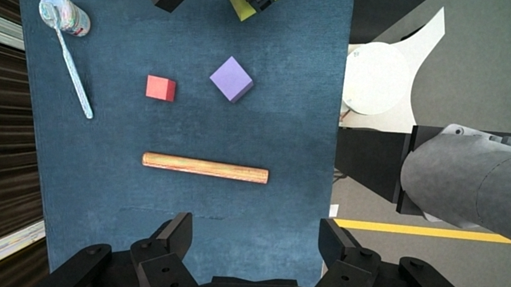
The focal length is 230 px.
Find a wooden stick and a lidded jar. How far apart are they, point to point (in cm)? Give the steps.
Wooden stick: pixel (233, 171), depth ~ 42.7 cm
Lidded jar: pixel (84, 26), depth ~ 40.0 cm
Difference in the image plane ~ 36.4 cm
Depth difference = 42.7 - 40.0 = 2.7 cm
Distance = sqrt(difference in the image plane**2 + depth difference**2) = sqrt(36.4**2 + 2.7**2) = 36.5 cm
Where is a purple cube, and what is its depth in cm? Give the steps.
Location: (227, 75)
Edges: (220, 66), (244, 93)
Span in the image = sqrt((244 - 220)**2 + (93 - 66)**2) = 36 px
Actual span ~ 6.2 cm
Distance = focal length * actual span / span in the image = 230 * 6.2 / 36 = 39.6 cm
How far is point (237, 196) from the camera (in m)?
0.463
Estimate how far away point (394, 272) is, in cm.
9.6
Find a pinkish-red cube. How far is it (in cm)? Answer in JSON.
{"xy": [165, 87], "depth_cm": 39.5}
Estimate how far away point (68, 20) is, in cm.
37.0
